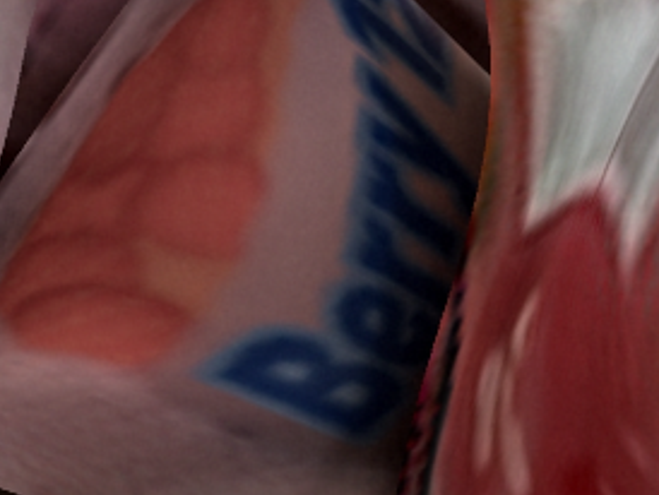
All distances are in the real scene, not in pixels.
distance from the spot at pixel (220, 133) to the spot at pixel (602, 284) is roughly 2 inches
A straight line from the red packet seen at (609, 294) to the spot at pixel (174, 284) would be 2 inches long.
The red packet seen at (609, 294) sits 6 inches from the camera.
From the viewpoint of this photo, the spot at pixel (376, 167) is 7 inches away.
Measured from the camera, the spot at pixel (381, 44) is 7 inches away.
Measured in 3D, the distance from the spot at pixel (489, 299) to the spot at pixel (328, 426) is 1 inch.
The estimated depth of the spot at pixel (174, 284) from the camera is 6 inches.
